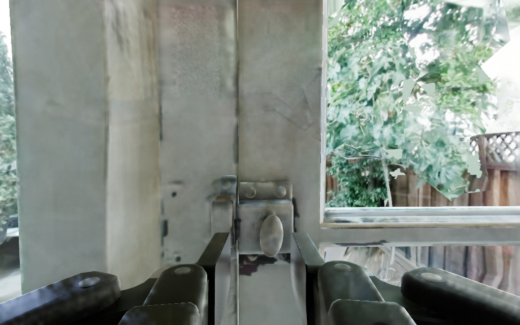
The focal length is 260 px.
From the current fingertip position, the point at <222, 136> is reached by moving 21 millimeters left, 53 millimeters up and 35 millimeters forward.
From the current fingertip position, the point at <170, 140> is reached by moving 47 millimeters left, 50 millimeters up and 28 millimeters forward.
From the current fingertip position, the point at <272, 70> is reached by moving 6 millimeters right, 89 millimeters up and 37 millimeters forward.
